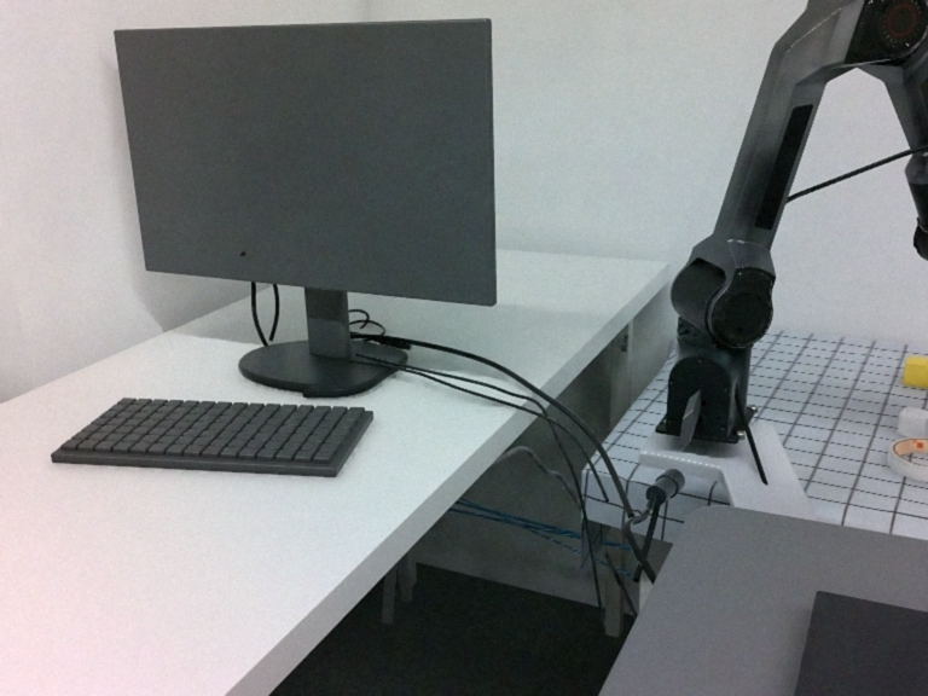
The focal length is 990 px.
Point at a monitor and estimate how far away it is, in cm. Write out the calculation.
Location: (225, 115)
Edges: (302, 24), (314, 397)
Size in pixels = √((314 − 302)² + (397 − 24)²) = 373 px
Actual size ≈ 41.5 cm
Depth = focal length × actual size ÷ size in pixels = 990 × 41.5 ÷ 373 = 110.1 cm
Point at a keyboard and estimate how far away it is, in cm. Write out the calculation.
Location: (232, 438)
Edges: (78, 431), (358, 442)
Size in pixels = √((358 − 78)² + (442 − 431)²) = 280 px
Actual size ≈ 29.8 cm
Depth = focal length × actual size ÷ size in pixels = 990 × 29.8 ÷ 280 = 105.4 cm
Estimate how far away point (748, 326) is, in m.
0.91
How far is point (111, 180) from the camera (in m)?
1.28
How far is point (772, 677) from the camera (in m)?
0.55
